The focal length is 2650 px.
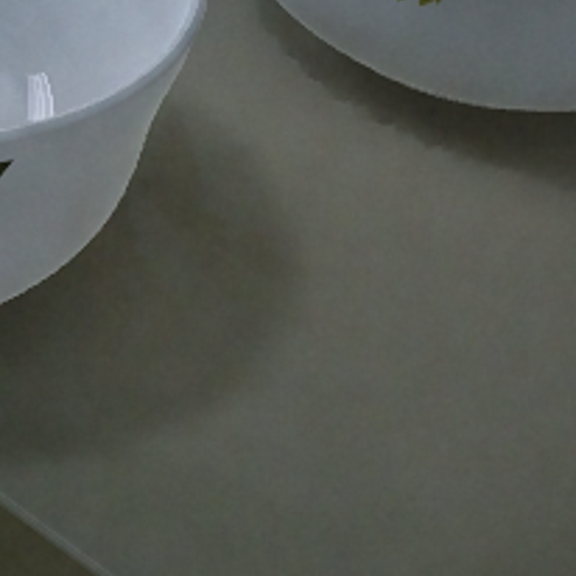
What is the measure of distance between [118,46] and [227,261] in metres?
0.048

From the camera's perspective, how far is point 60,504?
46.6 cm

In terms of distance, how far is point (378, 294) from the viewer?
1.749 feet

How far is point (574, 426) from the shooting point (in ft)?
1.680

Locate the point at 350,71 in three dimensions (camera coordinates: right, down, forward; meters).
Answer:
(0.014, -0.049, 0.598)

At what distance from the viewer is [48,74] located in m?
0.541

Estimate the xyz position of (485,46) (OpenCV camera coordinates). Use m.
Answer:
(0.041, -0.051, 0.556)

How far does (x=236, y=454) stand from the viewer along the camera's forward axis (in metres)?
0.486

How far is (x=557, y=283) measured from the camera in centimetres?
54.8

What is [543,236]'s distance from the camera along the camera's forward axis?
0.561 metres

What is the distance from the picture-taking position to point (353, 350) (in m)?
0.517

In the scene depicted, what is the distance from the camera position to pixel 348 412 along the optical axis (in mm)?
502

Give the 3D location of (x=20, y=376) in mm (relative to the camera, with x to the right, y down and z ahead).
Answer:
(-50, 16, 492)
